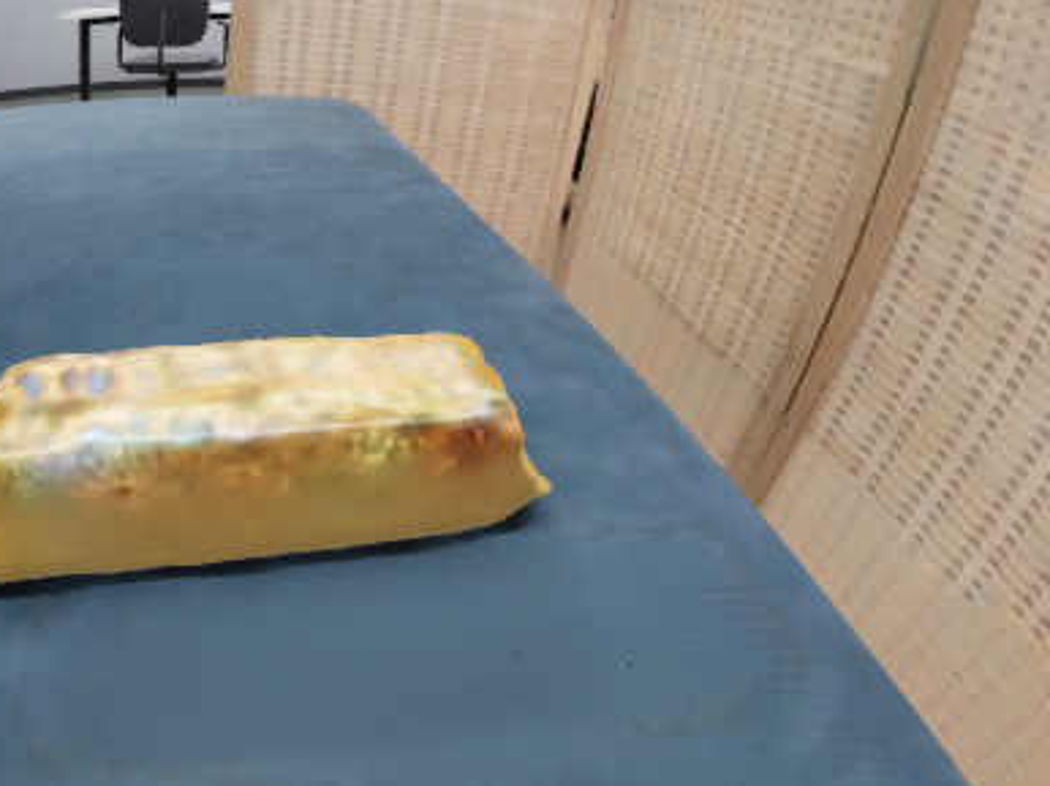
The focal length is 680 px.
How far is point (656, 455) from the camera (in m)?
0.262
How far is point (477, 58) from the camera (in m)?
0.827
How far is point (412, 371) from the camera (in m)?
0.197
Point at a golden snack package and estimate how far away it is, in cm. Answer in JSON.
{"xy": [316, 436], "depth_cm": 17.1}
